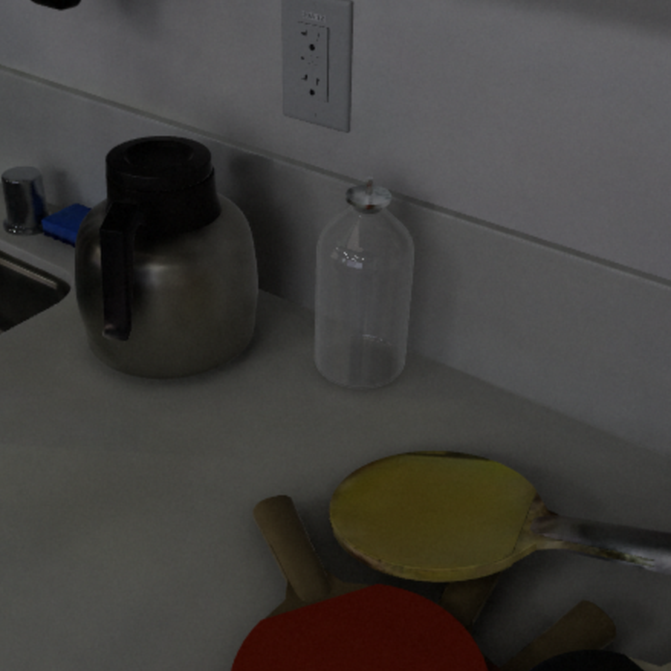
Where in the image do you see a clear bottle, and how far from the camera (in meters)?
[376, 259], 0.738 meters

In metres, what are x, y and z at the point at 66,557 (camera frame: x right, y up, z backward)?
(-0.187, -0.154, -0.653)

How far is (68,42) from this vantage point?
968 millimetres

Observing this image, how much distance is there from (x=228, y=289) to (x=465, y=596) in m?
0.34

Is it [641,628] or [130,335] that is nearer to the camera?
[641,628]

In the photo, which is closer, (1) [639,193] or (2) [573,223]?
(1) [639,193]

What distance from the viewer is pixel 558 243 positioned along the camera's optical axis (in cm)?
73.4

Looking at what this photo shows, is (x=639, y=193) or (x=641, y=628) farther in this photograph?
(x=639, y=193)

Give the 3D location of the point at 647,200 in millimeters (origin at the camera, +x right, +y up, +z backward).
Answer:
(235, 101, -673)

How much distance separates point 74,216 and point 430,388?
47.1 cm

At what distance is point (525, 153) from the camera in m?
0.71

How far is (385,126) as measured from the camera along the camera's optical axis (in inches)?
30.68

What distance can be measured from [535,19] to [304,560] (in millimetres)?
420

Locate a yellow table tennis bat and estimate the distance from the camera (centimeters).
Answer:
[390,503], 67.1 centimeters

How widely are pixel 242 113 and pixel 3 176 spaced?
1.017 feet

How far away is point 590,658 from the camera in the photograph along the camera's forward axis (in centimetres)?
53.4

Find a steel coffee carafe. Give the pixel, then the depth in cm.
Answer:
(182,257), 75.8 cm

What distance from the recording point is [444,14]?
0.70 m

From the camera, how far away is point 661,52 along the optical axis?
2.020 ft

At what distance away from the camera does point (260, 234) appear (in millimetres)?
913
